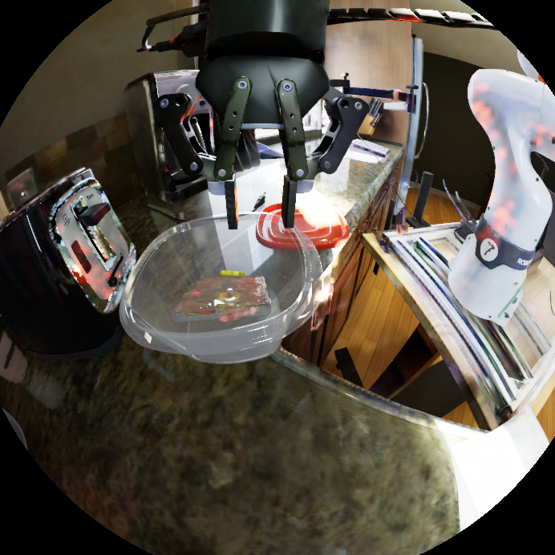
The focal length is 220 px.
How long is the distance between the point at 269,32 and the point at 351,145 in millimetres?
1194

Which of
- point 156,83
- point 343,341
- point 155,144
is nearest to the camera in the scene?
point 156,83

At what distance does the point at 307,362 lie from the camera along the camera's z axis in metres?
0.200

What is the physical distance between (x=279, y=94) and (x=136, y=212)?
0.558 metres

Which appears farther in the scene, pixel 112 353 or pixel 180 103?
pixel 112 353

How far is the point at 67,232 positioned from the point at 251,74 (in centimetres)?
21.3

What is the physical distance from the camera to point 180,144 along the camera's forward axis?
0.108 meters

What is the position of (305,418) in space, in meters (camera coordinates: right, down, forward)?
(0.022, 0.118, 0.156)

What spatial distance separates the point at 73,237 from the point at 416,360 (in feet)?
2.029

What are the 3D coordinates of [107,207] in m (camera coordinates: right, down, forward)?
(-0.188, -0.074, 0.182)

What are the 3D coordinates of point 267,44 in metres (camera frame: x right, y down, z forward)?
(-0.007, -0.121, 0.067)

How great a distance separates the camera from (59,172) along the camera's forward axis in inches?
13.16

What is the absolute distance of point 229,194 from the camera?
0.138 m

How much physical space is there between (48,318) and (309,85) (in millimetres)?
315

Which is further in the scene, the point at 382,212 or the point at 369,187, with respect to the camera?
the point at 382,212

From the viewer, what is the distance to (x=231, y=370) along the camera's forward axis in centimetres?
19.3

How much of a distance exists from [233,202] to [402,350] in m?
0.518

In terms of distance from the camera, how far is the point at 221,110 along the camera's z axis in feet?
0.329

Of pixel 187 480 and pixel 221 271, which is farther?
pixel 221 271

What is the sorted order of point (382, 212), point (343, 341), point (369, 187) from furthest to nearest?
point (343, 341) > point (382, 212) > point (369, 187)

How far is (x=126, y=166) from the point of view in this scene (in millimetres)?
512

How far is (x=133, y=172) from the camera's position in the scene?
0.542 metres

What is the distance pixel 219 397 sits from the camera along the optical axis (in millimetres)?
173
